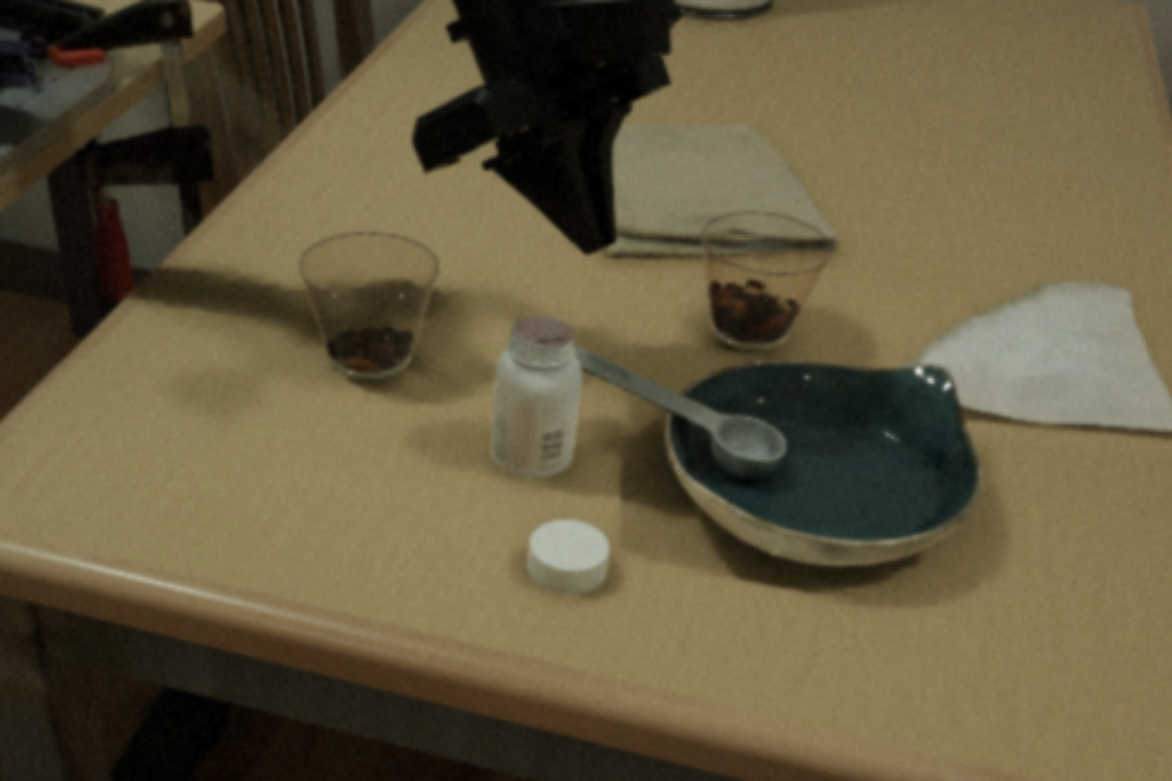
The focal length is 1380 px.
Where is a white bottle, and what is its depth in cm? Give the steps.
Position in the image: (550, 410)
Edges: (527, 478), (545, 316)
Span in pixels = sqrt((545 - 527)^2 + (478 - 316)^2) = 163 px
Real span ≈ 9.6 cm
Distance from the camera = focal length * real span / span in pixels = 1380 * 9.6 / 163 = 81.3 cm
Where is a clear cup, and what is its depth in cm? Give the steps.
Position in the image: (351, 281)
Edges: (369, 232), (369, 377)
Span in pixels = 377 - 232 = 145 px
Real span ≈ 9.9 cm
Distance from the camera = focal length * real span / span in pixels = 1380 * 9.9 / 145 = 94.2 cm
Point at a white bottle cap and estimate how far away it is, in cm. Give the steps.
Position in the image: (576, 566)
Edges: (527, 557), (608, 557)
Span in pixels = 608 - 527 = 81 px
Real span ≈ 4.4 cm
Distance from the camera = focal length * real span / span in pixels = 1380 * 4.4 / 81 = 75.0 cm
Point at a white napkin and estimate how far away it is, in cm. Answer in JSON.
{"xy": [1079, 360], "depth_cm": 95.0}
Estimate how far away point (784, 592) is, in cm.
75.9
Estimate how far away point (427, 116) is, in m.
0.722
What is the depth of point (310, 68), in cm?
167.7
